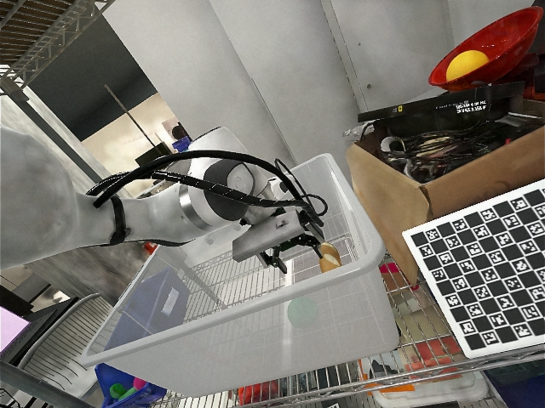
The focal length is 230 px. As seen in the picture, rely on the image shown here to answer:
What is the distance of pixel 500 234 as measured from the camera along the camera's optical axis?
13.47 inches

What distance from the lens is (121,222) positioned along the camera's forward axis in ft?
0.973

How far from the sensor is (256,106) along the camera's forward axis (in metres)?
1.246

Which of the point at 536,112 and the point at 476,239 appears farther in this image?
the point at 536,112

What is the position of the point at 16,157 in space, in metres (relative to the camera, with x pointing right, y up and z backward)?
(-0.160, 0.029, -0.144)

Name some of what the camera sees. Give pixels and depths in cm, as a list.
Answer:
- flat black box [509, 90]: 38.2 cm

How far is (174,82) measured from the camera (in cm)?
121.0

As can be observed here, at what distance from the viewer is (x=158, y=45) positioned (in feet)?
3.708

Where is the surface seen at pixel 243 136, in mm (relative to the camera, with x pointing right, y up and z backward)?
(-169, 390, -1330)

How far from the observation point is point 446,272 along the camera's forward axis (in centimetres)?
35.9

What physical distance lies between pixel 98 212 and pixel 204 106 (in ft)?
3.728

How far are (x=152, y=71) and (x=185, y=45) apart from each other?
8.72 inches

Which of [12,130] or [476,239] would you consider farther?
[476,239]

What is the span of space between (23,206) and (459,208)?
1.639ft

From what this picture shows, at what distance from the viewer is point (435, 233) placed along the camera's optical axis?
369mm

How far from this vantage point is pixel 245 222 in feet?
1.422

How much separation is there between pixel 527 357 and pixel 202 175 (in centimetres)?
52.1
